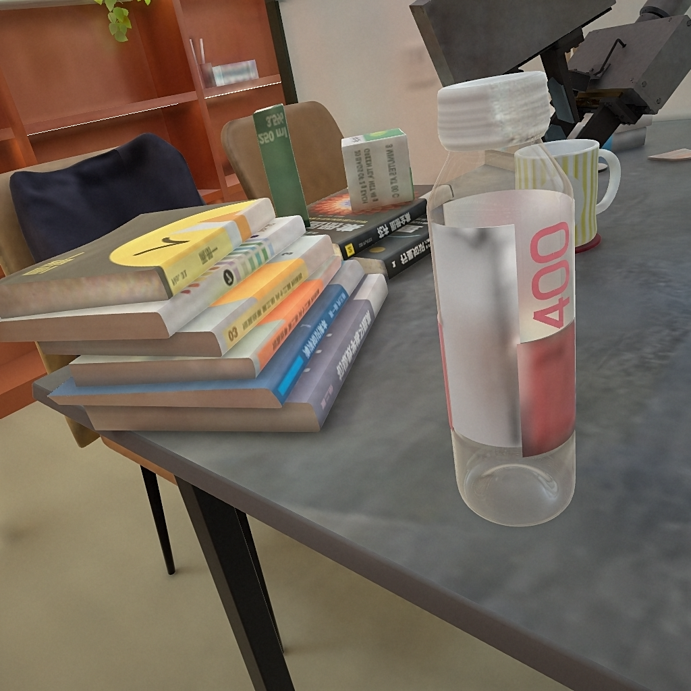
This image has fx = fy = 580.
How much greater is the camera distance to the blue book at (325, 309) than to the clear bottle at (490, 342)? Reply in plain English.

by 9.4 inches

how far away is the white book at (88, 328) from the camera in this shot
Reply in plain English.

About 15.6 inches from the camera.

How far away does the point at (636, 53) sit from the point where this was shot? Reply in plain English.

It's roughly 24.0 inches from the lens.

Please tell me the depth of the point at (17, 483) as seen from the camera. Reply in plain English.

About 69.2 inches.

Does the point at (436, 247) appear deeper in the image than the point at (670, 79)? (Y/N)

N

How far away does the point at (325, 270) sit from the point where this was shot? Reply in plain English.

The point at (325, 270) sits about 20.2 inches away.

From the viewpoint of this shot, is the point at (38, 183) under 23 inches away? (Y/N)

N

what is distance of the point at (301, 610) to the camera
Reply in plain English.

Looks like 45.9 inches.

